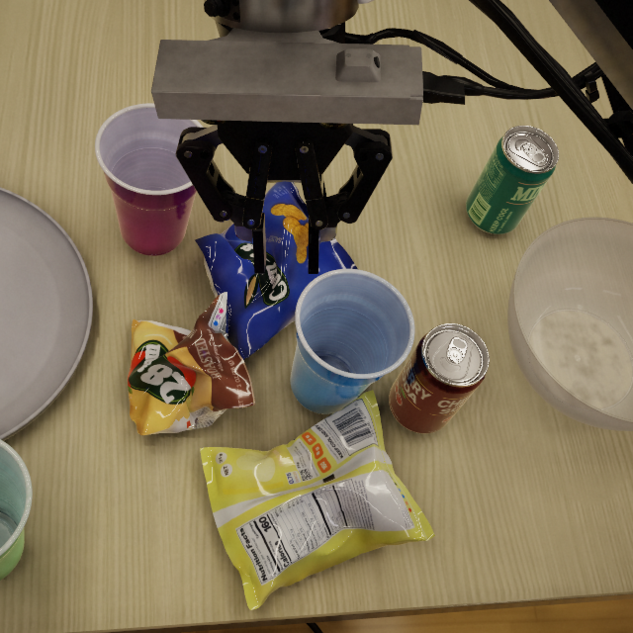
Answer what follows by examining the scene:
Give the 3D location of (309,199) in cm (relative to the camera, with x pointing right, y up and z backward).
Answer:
(-0.5, 7.5, -55.0)

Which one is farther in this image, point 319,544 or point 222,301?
point 222,301

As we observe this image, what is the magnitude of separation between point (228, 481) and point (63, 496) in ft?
0.418

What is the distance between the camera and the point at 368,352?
72.2cm

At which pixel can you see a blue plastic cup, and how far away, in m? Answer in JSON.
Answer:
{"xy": [354, 338], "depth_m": 0.729}

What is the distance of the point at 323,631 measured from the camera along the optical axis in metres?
1.334

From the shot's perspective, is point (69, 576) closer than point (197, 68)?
No

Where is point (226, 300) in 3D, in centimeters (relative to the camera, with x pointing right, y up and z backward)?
(-7.4, 1.4, -71.3)

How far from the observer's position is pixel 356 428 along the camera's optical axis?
0.680 meters

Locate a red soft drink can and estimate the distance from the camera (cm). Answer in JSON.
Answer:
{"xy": [432, 368], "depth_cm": 65.7}

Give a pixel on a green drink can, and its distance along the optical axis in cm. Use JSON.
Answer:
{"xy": [508, 178], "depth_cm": 78.0}

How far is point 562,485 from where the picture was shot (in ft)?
2.432

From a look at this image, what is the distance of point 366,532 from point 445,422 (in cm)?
12.1

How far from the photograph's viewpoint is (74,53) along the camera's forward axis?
2.867 ft

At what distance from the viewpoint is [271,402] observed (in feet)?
2.396

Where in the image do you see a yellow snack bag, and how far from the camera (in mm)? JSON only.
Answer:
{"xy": [259, 497], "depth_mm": 658}

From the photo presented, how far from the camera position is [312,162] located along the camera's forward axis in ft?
1.748

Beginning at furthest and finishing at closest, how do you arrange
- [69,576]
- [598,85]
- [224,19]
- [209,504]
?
[598,85]
[209,504]
[69,576]
[224,19]

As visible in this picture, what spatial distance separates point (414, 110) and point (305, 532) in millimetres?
348

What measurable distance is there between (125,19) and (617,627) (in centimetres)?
119.9

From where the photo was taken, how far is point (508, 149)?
2.552ft
